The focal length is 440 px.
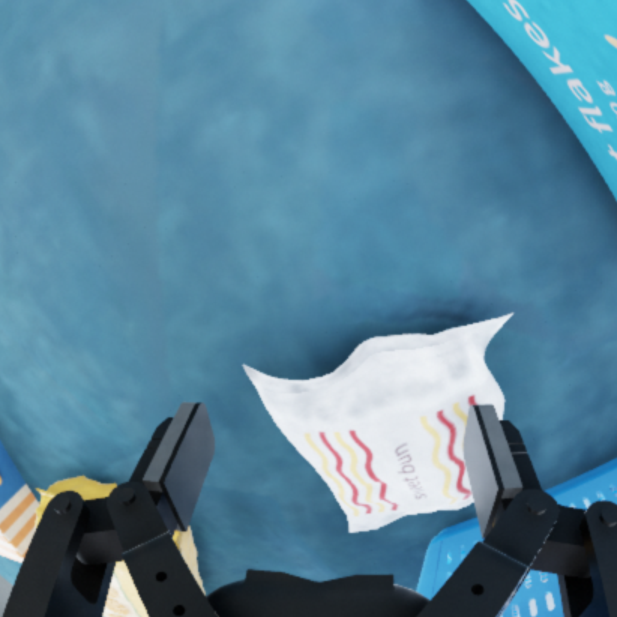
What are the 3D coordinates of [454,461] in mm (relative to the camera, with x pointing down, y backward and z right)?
(57, -150, 54)

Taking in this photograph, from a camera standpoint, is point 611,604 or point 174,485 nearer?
point 611,604

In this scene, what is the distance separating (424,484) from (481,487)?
4.8cm

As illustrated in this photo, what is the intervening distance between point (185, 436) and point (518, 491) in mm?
93

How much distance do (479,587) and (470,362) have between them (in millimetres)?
84

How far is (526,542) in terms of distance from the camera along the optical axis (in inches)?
2.99

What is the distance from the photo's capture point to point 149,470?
108 mm

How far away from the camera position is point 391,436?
0.15 m

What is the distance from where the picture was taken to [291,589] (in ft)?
0.25

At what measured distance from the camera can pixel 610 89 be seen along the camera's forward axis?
0.255ft

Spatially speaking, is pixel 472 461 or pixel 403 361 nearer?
pixel 472 461

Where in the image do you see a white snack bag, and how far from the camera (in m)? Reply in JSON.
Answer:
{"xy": [385, 410], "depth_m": 0.145}

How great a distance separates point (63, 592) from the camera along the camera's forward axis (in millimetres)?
75

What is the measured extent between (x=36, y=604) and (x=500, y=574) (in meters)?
0.10

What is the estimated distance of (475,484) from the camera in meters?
0.11

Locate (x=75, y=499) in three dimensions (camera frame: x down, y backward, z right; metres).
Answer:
(0.048, -0.097, -0.063)

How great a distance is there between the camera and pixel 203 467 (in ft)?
0.43

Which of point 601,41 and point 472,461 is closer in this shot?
point 601,41
